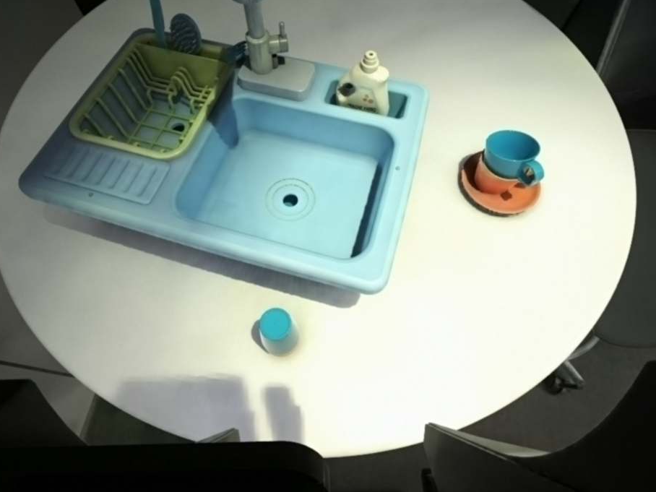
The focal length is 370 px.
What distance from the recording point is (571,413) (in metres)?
1.38

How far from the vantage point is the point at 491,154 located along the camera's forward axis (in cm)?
43.3

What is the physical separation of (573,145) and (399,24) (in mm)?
342

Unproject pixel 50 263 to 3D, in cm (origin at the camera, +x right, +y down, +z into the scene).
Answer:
(-33.6, 2.1, 43.4)

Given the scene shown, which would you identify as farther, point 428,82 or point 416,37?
point 416,37

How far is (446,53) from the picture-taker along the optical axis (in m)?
0.60

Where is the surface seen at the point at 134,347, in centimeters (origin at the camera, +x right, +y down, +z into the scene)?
(-21.1, 11.1, 39.7)

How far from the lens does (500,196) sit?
48.5cm

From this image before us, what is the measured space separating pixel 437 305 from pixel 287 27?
1.719ft

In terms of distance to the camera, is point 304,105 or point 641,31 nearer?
point 304,105

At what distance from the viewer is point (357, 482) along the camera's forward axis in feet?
4.16

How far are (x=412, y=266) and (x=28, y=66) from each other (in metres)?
1.08

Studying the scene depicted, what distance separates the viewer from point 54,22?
96.1 cm

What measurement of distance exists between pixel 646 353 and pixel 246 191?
1753mm

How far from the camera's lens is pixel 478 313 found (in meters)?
0.42

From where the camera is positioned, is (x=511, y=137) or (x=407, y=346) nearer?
(x=407, y=346)

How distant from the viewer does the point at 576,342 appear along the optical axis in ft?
1.36
